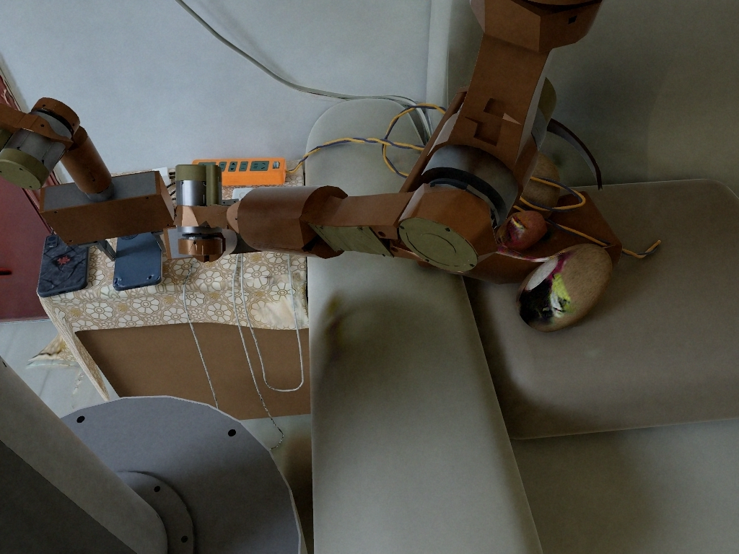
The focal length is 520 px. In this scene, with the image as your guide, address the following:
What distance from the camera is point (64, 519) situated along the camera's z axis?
18.71 inches

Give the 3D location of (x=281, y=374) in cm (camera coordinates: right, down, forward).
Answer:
(-18.4, 20.2, 107.9)

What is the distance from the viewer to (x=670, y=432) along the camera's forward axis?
72.5cm

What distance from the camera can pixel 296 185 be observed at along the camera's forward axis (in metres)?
1.025

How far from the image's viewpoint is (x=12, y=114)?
0.553 meters

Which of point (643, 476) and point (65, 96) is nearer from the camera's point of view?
point (643, 476)

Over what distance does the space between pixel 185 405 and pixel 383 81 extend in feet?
2.276

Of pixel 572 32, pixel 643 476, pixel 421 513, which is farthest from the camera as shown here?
pixel 643 476

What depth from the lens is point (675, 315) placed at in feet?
2.190

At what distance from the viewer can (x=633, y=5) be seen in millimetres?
742

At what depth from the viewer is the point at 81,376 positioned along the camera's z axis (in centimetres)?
128.5

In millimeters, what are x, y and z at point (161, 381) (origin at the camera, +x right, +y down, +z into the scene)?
(-424, 212, 1055)

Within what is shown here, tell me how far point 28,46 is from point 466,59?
0.745 metres

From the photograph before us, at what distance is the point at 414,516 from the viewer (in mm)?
469

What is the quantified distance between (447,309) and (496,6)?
44.1 centimetres

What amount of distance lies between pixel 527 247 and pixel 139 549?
603 millimetres

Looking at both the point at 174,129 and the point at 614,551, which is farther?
the point at 174,129
